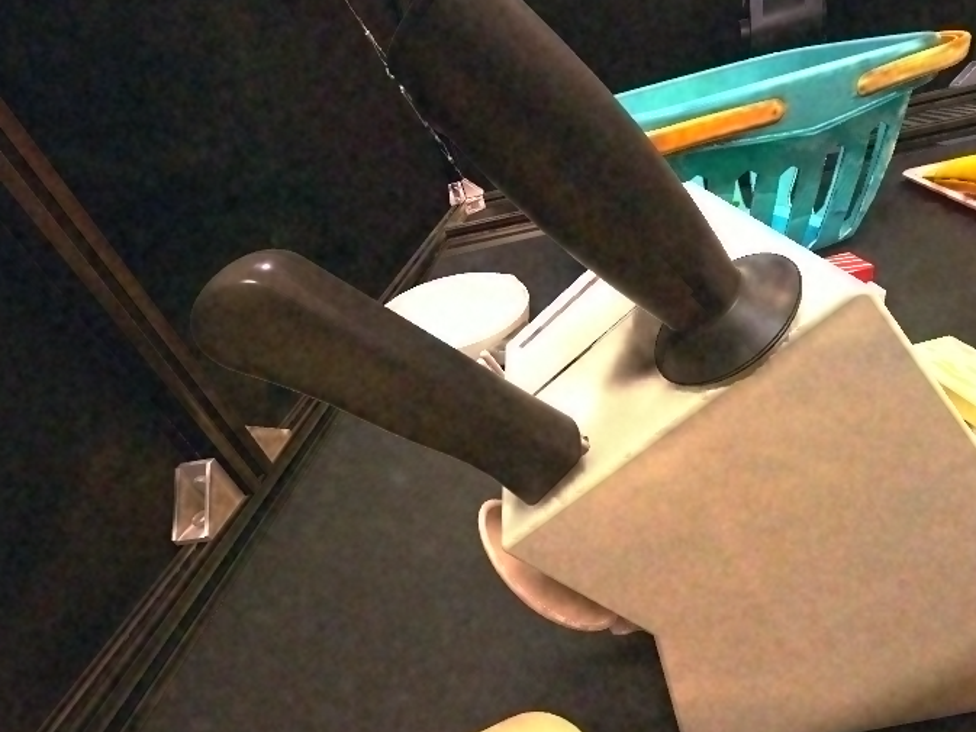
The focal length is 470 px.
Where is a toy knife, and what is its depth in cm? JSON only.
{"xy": [348, 347], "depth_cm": 5.8}
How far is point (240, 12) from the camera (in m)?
0.323
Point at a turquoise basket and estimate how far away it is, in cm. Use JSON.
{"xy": [718, 118], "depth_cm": 25.3}
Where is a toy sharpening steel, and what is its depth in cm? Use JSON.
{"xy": [443, 57], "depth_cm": 4.5}
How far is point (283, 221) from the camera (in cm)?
33.0
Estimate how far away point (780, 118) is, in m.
0.263
